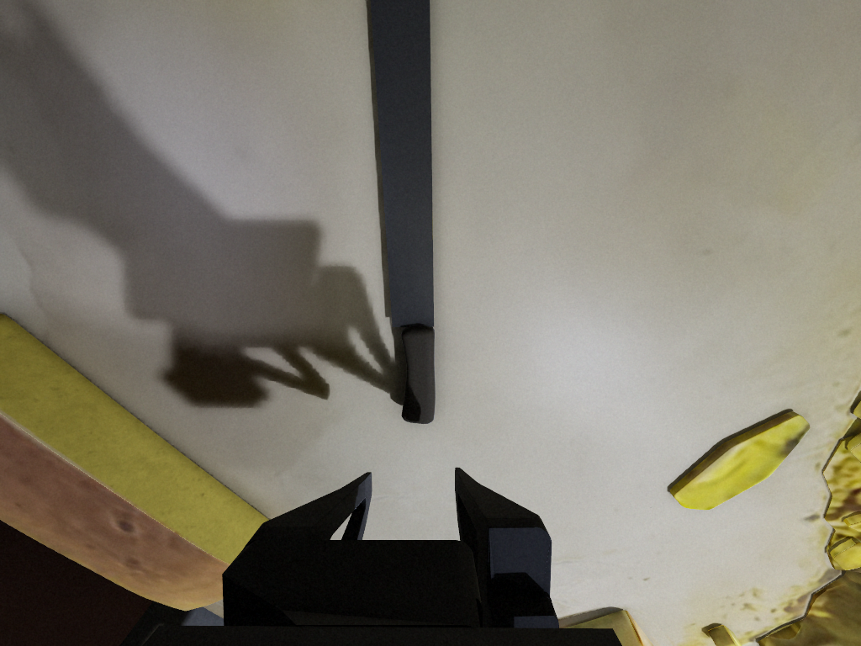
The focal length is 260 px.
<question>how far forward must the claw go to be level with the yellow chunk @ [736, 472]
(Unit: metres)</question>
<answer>Around 0.050 m</answer>
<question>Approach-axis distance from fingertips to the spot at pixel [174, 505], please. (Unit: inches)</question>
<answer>Around 1.5 in</answer>
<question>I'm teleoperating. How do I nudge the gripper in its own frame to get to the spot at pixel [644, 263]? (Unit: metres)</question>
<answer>0.142 m right, 0.130 m up, 0.013 m forward</answer>
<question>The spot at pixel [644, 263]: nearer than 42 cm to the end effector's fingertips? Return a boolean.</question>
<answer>True</answer>
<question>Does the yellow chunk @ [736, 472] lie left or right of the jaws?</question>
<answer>Right</answer>
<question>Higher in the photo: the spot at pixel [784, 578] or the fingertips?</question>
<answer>The fingertips</answer>
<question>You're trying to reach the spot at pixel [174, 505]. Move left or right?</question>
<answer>Left</answer>
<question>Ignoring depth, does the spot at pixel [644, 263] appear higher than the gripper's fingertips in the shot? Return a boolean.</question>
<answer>True</answer>
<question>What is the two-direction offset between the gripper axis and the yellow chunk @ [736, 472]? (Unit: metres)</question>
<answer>0.255 m right, 0.028 m down</answer>
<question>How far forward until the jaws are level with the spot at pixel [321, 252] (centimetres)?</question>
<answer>Around 1.4 cm</answer>
